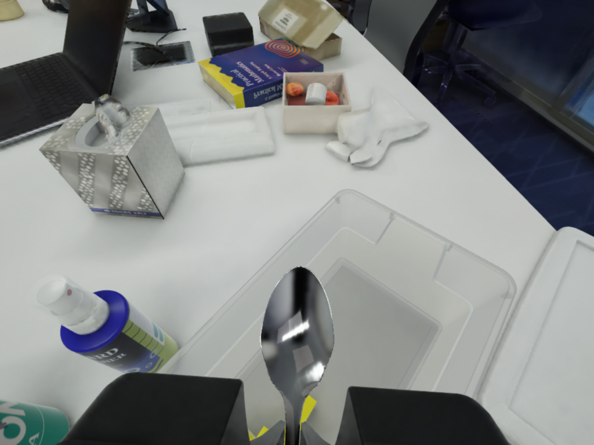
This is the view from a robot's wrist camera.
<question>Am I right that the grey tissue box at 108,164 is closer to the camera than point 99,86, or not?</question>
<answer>Yes</answer>
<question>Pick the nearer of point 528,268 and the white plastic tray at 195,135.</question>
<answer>Point 528,268</answer>
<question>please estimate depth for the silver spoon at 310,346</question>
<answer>Roughly 15.9 cm</answer>
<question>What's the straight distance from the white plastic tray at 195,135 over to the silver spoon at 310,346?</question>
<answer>Roughly 51.7 cm</answer>
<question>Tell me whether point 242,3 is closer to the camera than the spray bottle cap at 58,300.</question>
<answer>No</answer>
